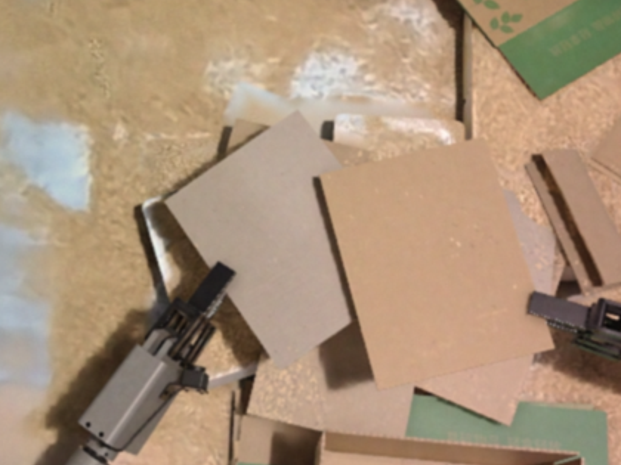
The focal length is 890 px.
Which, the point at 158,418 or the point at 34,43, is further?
the point at 34,43

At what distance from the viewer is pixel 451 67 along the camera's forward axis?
4.118 ft

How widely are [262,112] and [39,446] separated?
0.520 m

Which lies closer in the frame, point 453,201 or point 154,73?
point 453,201

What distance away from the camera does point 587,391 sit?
1.109 m

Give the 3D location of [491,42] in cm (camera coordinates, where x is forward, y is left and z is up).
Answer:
(117.8, -23.8, 25.1)

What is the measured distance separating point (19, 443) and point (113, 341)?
16.2cm

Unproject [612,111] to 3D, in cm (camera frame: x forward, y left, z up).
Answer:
(114.5, -38.5, 15.5)

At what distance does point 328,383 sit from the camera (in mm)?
1026

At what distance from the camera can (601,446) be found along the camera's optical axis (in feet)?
3.461

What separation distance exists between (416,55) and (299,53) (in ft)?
0.540

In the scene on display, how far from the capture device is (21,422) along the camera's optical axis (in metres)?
1.074

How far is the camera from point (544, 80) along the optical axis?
3.815 ft

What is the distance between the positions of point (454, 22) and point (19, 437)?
80.8 cm

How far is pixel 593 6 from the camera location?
1203 mm

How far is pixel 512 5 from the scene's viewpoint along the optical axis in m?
1.198

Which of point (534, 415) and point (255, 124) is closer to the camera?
point (534, 415)
